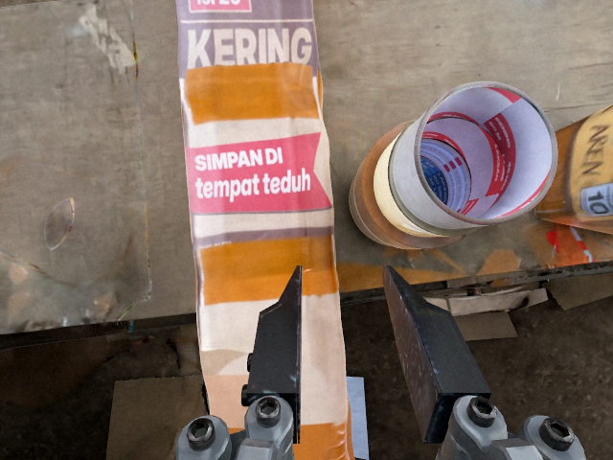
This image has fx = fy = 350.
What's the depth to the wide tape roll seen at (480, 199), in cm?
26.5
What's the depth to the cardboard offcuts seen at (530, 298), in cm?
58.9
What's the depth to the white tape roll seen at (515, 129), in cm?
21.7
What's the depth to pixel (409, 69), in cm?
38.4
